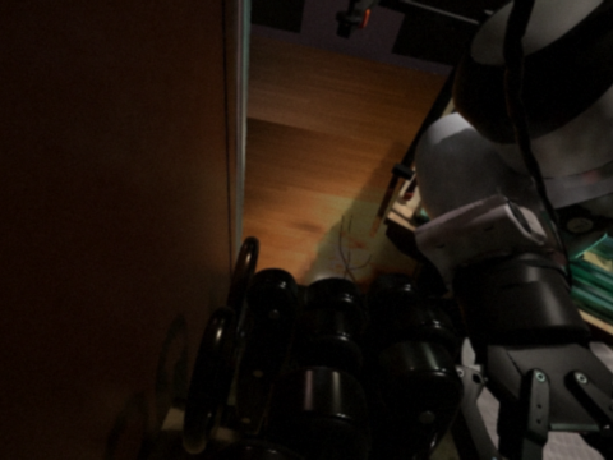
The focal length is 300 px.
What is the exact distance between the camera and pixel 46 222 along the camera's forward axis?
0.066m

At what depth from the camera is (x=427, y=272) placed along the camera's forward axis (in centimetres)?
144.4

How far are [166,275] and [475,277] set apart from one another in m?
0.222

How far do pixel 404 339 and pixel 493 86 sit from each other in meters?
0.182

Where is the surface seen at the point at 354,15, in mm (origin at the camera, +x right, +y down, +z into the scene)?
(68, -309, 443)

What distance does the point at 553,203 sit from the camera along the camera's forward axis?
28.2 centimetres

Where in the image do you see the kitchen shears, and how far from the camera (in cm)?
(215,373), 8.7 cm

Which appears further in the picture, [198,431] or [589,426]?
[589,426]

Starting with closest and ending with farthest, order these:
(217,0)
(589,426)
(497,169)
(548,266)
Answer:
(217,0) → (589,426) → (548,266) → (497,169)

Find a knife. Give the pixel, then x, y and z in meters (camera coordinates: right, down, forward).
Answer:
(264, 354), at (-0.019, 0.057, 0.138)

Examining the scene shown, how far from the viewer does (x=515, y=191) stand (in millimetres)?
262

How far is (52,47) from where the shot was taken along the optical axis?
0.192ft

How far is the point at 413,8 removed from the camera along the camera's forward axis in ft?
2.123

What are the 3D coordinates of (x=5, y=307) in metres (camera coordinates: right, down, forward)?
(-0.062, 0.016, 0.059)

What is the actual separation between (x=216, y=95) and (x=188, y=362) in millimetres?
197

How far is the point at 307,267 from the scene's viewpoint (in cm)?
155.4

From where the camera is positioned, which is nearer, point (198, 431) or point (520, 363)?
point (198, 431)

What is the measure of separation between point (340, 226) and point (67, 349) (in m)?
1.703

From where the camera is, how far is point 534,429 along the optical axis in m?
0.187
